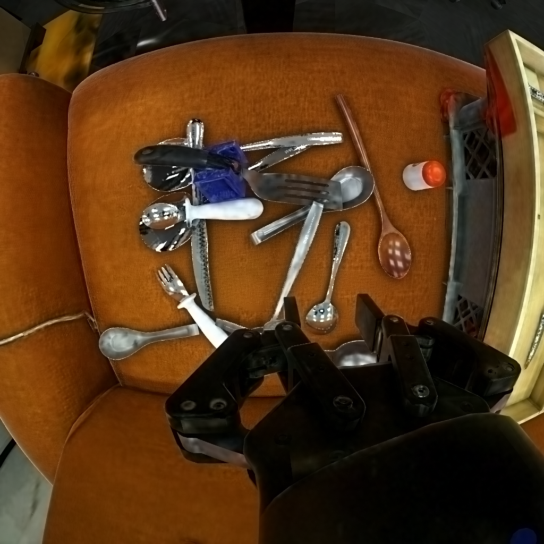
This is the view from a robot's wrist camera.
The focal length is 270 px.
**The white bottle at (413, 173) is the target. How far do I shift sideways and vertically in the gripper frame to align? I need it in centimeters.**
right by 12.6; up by 10.1

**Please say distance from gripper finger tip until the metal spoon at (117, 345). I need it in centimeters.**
32.0

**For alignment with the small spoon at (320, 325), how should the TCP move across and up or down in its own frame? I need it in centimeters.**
right by 2.6; down by 8.8

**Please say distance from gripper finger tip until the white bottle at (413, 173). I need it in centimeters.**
20.8

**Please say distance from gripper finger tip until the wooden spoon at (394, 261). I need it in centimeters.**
18.7

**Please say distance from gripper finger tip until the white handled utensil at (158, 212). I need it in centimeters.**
19.7

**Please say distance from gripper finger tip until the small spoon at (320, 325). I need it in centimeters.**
16.4

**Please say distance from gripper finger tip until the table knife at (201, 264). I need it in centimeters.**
18.0

